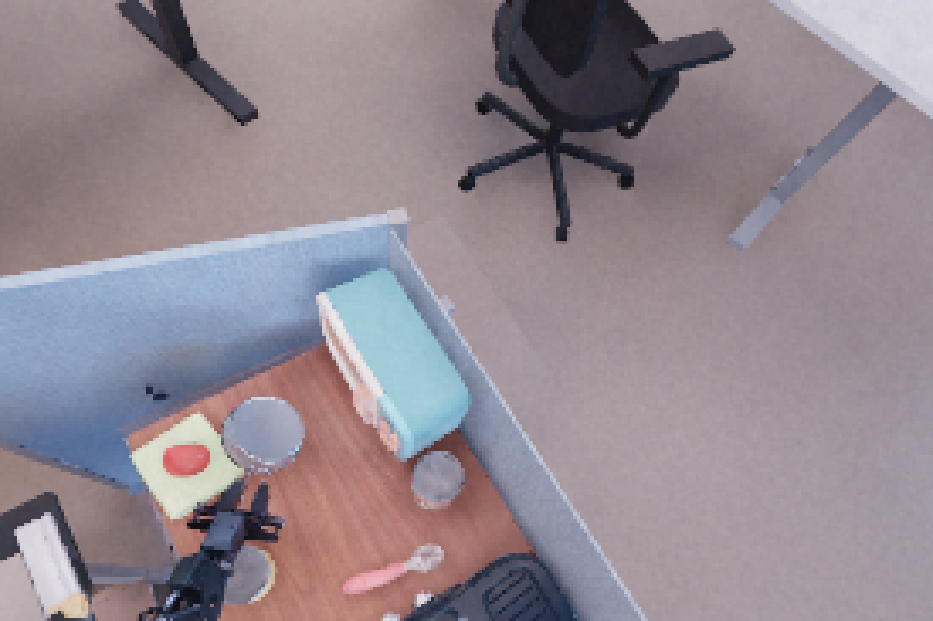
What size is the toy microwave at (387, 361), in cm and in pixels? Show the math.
Real span ≈ 23.2 cm
Edges: (338, 285), (437, 437)
Span in pixels = sqrt((437 - 338)^2 + (437 - 285)^2) = 181 px
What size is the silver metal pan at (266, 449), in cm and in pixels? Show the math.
Real span ≈ 9.5 cm
Edges: (234, 464), (291, 407)
Span in pixels = sqrt((291 - 234)^2 + (464 - 407)^2) = 81 px
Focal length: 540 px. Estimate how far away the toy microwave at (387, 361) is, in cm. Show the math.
Depth = focal length * real span / span in pixels = 540 * 23.2 / 181 = 69.2 cm
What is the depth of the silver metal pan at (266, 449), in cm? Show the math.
Depth = focal length * real span / span in pixels = 540 * 9.5 / 81 = 63.3 cm
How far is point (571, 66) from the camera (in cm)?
124.9
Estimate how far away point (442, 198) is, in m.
1.831
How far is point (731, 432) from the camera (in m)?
1.681
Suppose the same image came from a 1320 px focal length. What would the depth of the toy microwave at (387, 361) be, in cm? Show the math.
Depth = focal length * real span / span in pixels = 1320 * 23.2 / 181 = 169.2 cm
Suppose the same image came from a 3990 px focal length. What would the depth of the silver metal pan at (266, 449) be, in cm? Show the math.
Depth = focal length * real span / span in pixels = 3990 * 9.5 / 81 = 468.0 cm
